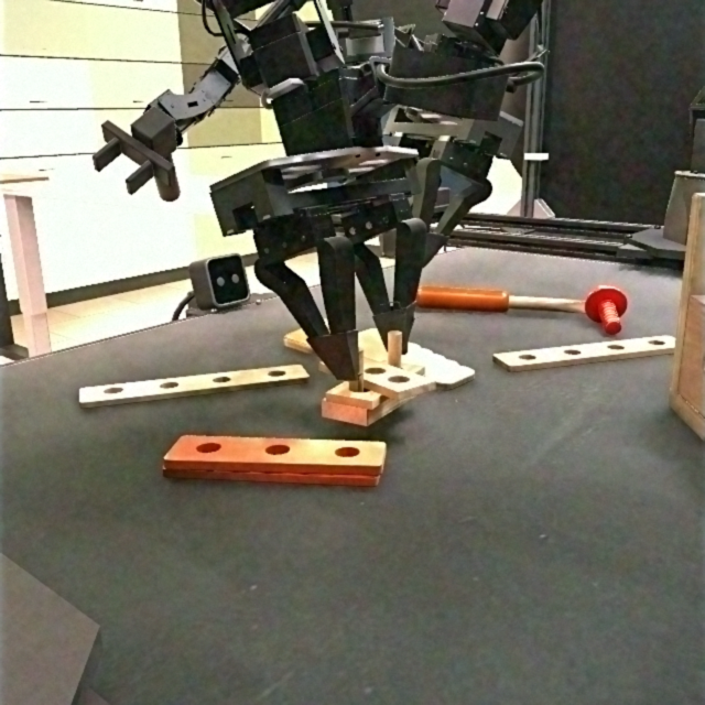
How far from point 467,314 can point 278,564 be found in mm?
418

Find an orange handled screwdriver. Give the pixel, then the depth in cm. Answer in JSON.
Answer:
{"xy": [488, 304], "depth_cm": 68.3}

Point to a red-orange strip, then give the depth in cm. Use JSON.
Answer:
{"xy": [221, 453], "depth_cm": 38.8}

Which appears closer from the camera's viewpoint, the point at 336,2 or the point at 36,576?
the point at 36,576

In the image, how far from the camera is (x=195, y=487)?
378 millimetres

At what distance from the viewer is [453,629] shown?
27.1cm

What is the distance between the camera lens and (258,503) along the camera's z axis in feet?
1.184

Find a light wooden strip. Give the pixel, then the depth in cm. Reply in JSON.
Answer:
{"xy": [629, 347], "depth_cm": 56.6}

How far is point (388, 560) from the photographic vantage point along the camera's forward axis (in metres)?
0.314

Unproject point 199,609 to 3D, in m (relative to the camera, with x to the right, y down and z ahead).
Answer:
(-0.056, 0.095, 0.284)

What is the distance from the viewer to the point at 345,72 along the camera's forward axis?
39.8cm

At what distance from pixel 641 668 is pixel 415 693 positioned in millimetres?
75

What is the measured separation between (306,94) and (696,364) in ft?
0.847

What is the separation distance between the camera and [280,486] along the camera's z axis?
37.8 cm

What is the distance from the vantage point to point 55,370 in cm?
55.8

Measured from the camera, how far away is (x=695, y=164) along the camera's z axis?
0.861 m

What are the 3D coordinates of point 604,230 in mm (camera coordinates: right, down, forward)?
(358, -173, 1094)

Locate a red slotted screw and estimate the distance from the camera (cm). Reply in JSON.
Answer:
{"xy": [600, 311], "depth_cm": 63.2}

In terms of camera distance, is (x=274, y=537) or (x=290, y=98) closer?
(x=274, y=537)

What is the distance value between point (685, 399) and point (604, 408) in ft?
0.154

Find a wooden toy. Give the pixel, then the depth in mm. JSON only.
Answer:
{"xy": [333, 410], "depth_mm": 421}

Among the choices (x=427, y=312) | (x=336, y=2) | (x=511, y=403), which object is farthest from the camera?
(x=336, y=2)
